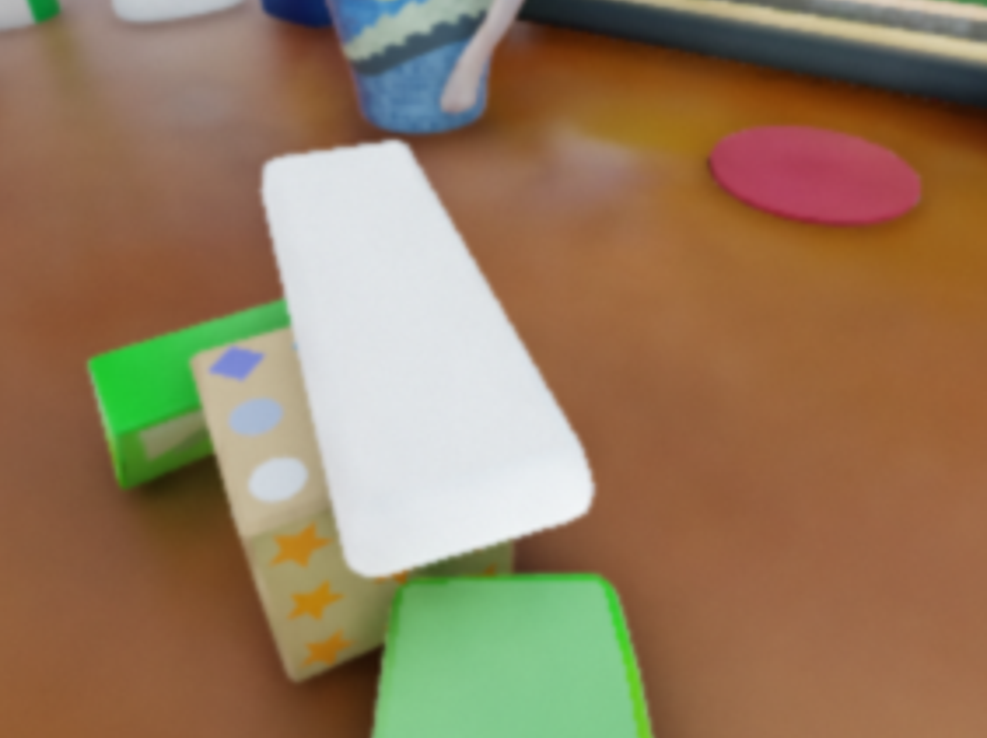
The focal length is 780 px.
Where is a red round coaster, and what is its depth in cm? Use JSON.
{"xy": [778, 159], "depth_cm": 34.7}
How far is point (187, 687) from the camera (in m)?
0.164
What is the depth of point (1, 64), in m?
0.445
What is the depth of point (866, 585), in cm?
18.3
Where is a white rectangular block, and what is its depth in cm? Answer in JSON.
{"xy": [442, 379], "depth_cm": 14.0}
